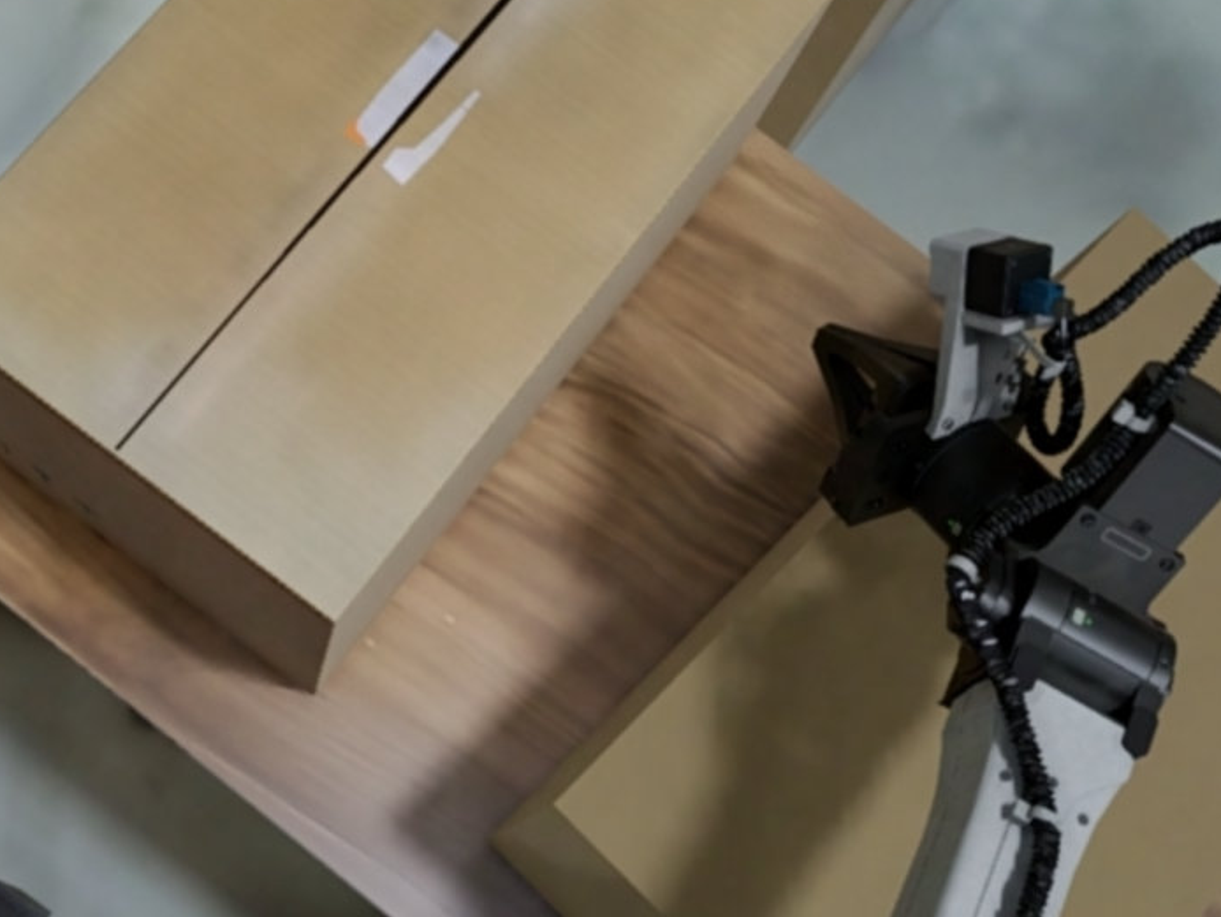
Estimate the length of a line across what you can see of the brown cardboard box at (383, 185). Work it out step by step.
Physical span ≈ 30.3 cm
Endpoints: (158, 9), (589, 346)
Span in the image = √((589 − 158)² + (346 − 9)²) = 547 px
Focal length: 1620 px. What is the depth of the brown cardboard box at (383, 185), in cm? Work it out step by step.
Distance from the camera = focal length × physical span ÷ span in the image = 1620 × 30.3 ÷ 547 = 89.7 cm
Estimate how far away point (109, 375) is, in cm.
83.2
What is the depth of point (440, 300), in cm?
86.1
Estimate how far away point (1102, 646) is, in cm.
65.5
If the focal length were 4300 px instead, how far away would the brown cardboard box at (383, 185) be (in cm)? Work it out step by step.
Distance from the camera = focal length × physical span ÷ span in the image = 4300 × 30.3 ÷ 547 = 238.2 cm
